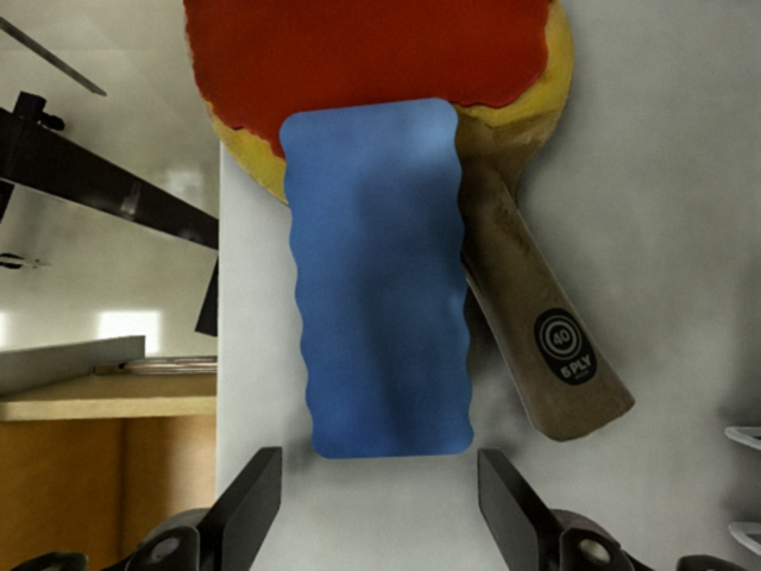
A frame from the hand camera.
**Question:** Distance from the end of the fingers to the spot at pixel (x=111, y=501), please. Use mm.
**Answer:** That's about 312 millimeters.

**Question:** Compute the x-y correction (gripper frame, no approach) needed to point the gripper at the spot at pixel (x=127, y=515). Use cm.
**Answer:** Move 23.9 centimeters left and 13.9 centimeters down.

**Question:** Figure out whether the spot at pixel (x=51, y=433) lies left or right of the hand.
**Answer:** Left, that's it.

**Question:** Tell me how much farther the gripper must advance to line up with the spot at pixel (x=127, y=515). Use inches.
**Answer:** Looks like 6.3 inches.

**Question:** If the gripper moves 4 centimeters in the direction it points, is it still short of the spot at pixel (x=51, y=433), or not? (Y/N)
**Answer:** Y

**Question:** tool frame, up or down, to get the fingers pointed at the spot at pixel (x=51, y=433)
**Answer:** You'd move down.

